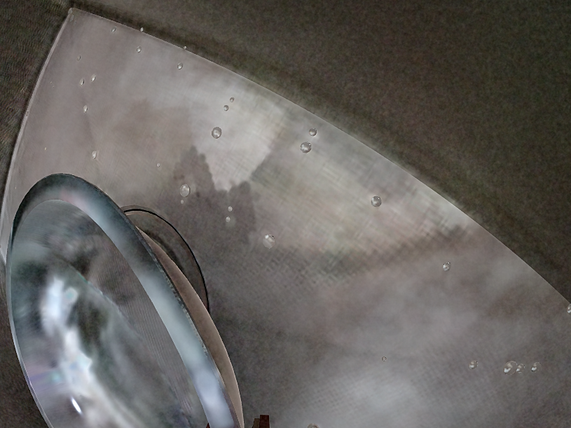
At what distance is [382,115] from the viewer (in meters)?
0.105

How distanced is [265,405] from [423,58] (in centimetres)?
17.5

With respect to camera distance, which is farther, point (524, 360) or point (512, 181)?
point (524, 360)

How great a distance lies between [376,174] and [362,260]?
0.122ft

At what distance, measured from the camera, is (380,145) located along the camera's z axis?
0.124m

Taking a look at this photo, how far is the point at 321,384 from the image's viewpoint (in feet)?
0.462

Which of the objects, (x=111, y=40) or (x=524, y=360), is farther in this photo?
(x=111, y=40)

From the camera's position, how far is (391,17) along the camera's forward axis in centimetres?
4.1

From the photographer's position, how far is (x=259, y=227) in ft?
0.493

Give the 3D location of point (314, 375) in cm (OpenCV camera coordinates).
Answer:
(1.5, 8.1, 14.3)

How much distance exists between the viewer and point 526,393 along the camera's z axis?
0.101 metres

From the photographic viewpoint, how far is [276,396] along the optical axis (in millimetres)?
151

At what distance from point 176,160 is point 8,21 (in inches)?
10.02

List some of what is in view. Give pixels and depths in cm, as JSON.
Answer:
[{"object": "metal basin", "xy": [122, 413], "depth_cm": 18.2}]

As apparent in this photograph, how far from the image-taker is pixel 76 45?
0.211m

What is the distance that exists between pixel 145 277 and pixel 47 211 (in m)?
0.106

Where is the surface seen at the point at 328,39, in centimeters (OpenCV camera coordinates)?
(1.0, -4.2, 6.7)

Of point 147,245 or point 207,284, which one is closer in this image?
point 147,245
